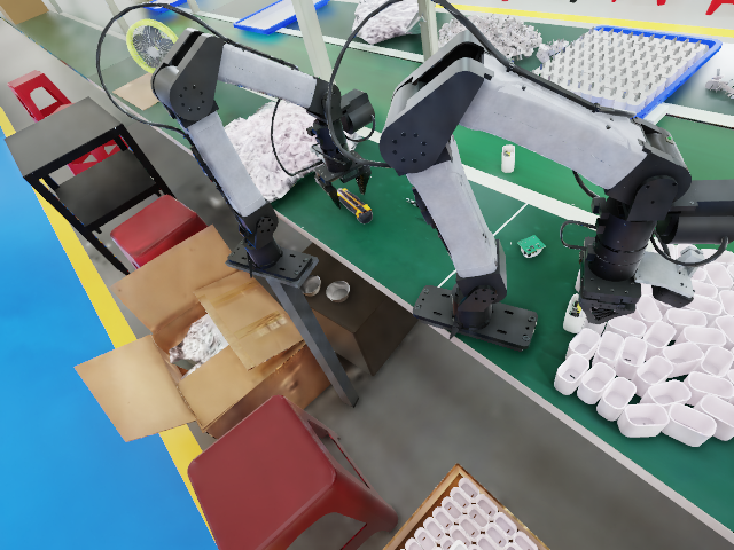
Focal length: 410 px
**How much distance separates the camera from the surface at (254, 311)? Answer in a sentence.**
The surface at (254, 311) appears at a camera distance of 1.391 m.

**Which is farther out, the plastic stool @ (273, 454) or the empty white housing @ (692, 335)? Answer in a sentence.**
From the camera's viewpoint, the farther of the plastic stool @ (273, 454) and the empty white housing @ (692, 335) is the plastic stool.

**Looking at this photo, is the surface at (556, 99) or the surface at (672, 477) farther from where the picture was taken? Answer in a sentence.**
In terms of distance to the camera, between the surface at (556, 99) and the surface at (672, 477) the larger belongs to the surface at (672, 477).

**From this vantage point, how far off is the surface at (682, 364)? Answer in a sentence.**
The distance between the lens and the surface at (682, 364) is 0.552 m.

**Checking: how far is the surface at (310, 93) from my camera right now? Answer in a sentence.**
The distance between the camera and the surface at (310, 93) comes out to 0.727 m.

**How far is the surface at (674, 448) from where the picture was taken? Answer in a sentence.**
The camera depth at the surface at (674, 448) is 0.526 m.

